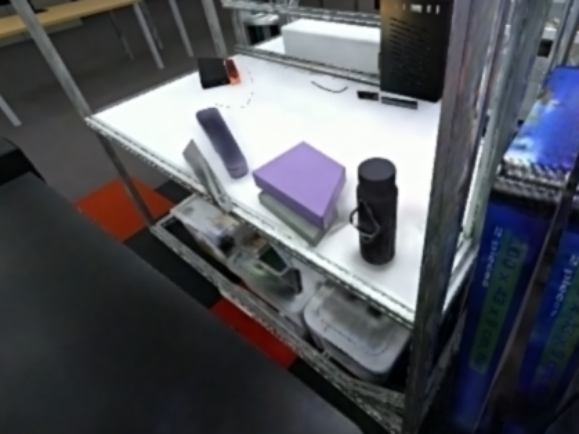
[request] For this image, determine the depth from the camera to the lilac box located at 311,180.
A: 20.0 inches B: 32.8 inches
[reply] B
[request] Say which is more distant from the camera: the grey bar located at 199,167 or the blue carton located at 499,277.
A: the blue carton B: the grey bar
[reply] B
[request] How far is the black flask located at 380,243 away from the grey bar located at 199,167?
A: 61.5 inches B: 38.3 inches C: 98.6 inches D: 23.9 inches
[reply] D
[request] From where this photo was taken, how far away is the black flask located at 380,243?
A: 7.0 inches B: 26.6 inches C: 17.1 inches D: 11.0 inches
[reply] B
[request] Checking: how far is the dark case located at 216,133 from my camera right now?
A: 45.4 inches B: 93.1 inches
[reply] A
